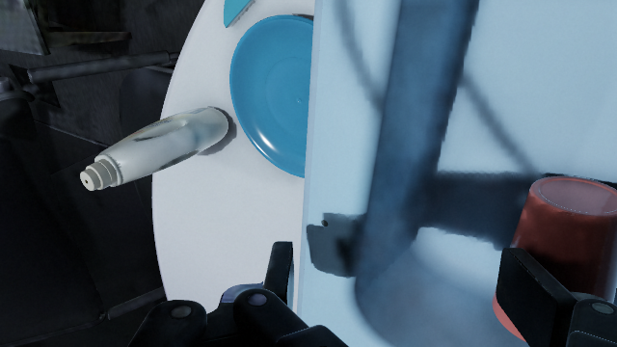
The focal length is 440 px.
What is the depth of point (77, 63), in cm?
66.3
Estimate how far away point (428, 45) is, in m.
0.143
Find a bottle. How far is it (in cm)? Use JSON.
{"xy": [158, 151], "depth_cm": 26.8}
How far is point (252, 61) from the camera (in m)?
0.268
